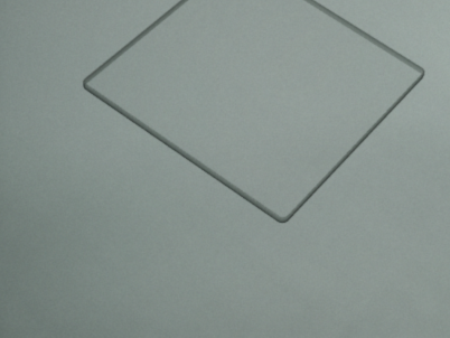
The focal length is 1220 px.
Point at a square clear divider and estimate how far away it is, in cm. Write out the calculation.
Pixel: (308, 94)
Edges: (161, 14), (356, 148)
Size in the image = √((356 − 161)² + (148 − 14)²) = 237 px
Physical size ≈ 5.1 cm
Depth = focal length × physical size / size in the image = 1220 × 5.1 / 237 = 26.3 cm
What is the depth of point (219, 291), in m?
0.219
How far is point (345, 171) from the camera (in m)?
0.240
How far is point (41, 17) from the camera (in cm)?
25.2
